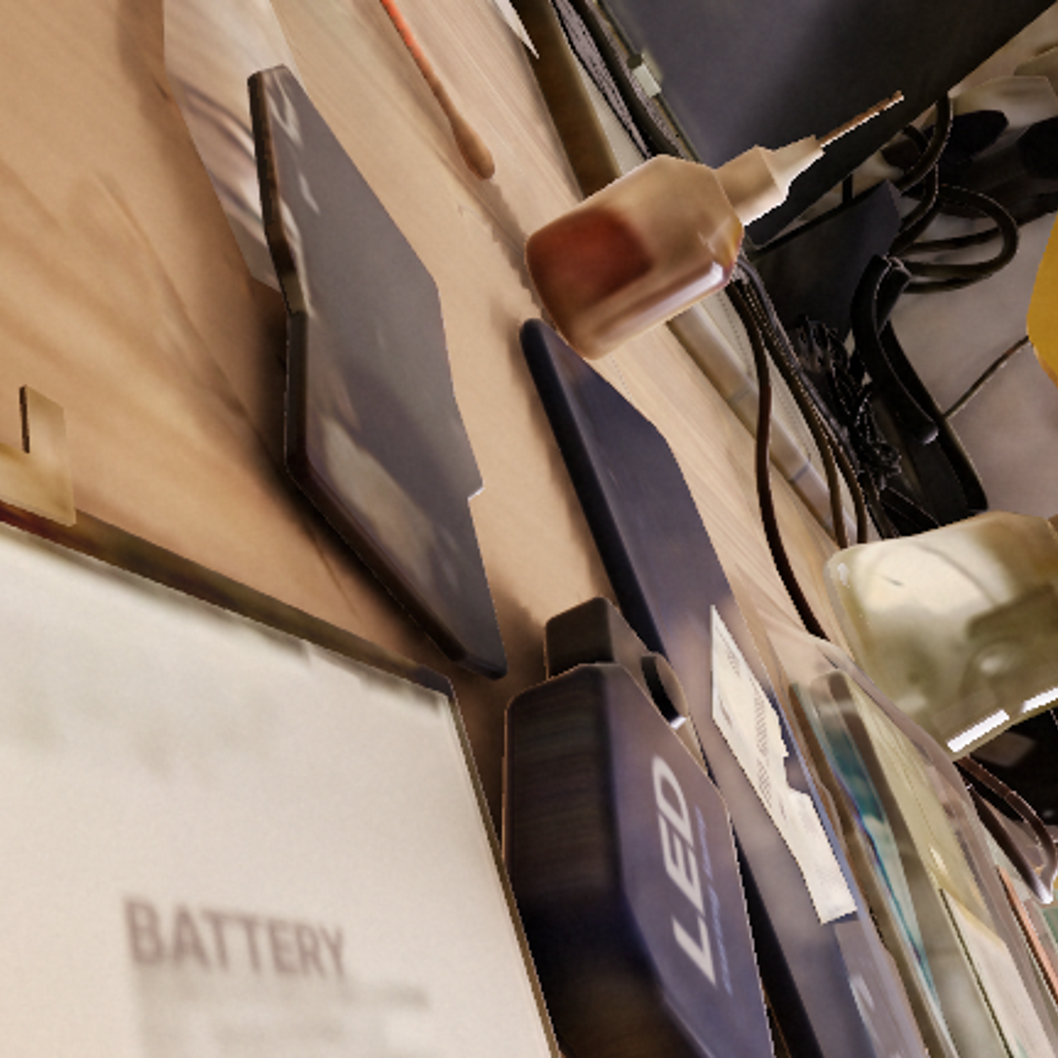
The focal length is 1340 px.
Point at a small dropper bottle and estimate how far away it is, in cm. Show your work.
Position in the image: (618, 236)
Opposite edges: (544, 306), (726, 200)
Span in the image = sqrt((726 - 544)**2 + (306 - 200)**2) = 211 px
True span ~ 3.6 cm
Distance from the camera = focal length * true span / span in the image = 1340 * 3.6 / 211 = 22.9 cm
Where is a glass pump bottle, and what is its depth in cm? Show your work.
Position in the image: (946, 655)
Opposite edges: (924, 531), (1020, 722)
Span in the image = sqrt((1020 - 924)**2 + (722 - 531)**2) = 214 px
True span ~ 6.1 cm
Distance from the camera = focal length * true span / span in the image = 1340 * 6.1 / 214 = 38.2 cm
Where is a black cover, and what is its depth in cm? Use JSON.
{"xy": [407, 444], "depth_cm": 13.4}
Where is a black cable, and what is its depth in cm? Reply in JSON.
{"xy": [772, 348], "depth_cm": 45.5}
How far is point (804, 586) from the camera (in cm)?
37.8
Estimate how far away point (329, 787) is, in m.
0.087
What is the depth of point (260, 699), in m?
0.084
